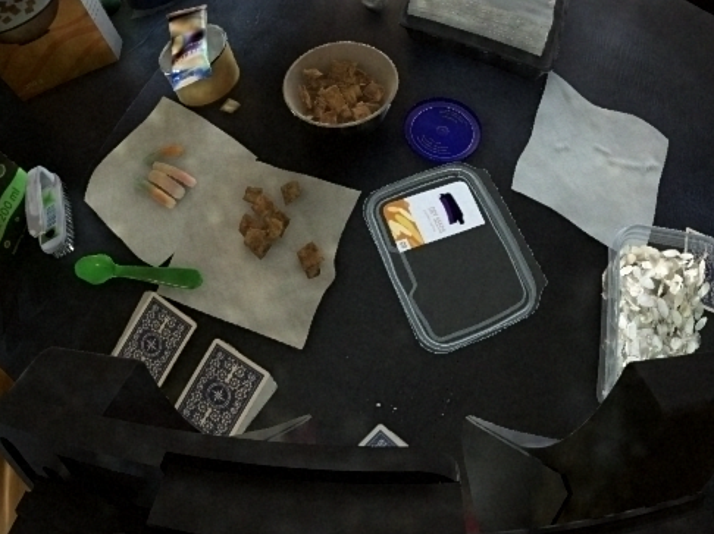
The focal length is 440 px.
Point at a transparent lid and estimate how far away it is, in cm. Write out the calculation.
Location: (491, 285)
Opposite edges: (421, 172), (492, 334)
Size in the image = √((492 − 421)² + (334 − 172)²) = 177 px
Physical size ≈ 17.4 cm
Depth = focal length × physical size ÷ size in the image = 440 × 17.4 ÷ 177 = 43.3 cm
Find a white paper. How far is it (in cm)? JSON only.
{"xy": [281, 294], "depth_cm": 39.6}
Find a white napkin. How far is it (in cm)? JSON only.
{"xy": [589, 154], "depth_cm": 45.6}
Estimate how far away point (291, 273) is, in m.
0.403
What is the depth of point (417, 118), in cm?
46.9
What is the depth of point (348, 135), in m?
0.417
